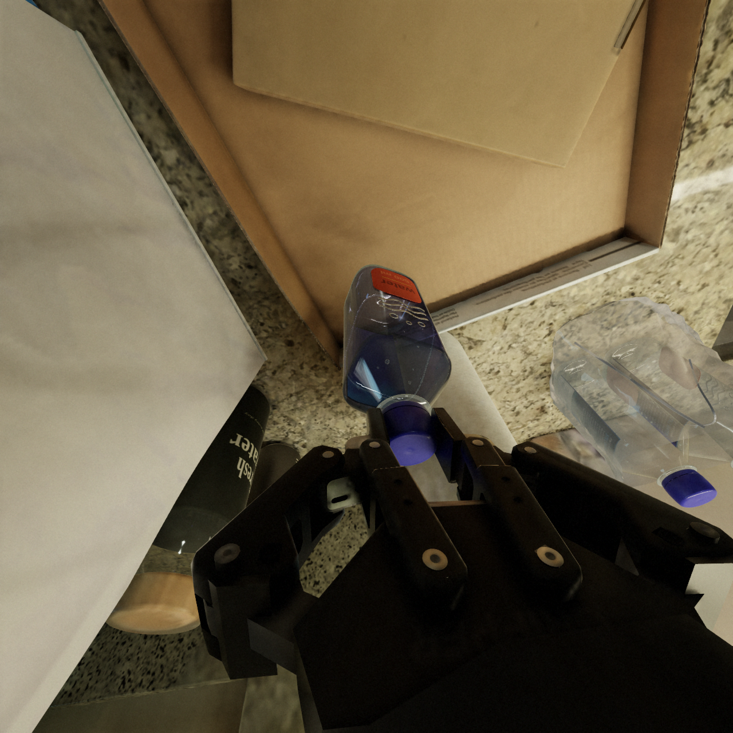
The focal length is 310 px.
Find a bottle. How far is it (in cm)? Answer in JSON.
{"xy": [393, 367], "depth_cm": 17.1}
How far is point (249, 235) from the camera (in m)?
0.24
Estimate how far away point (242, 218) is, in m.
0.24
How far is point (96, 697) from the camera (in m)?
0.44
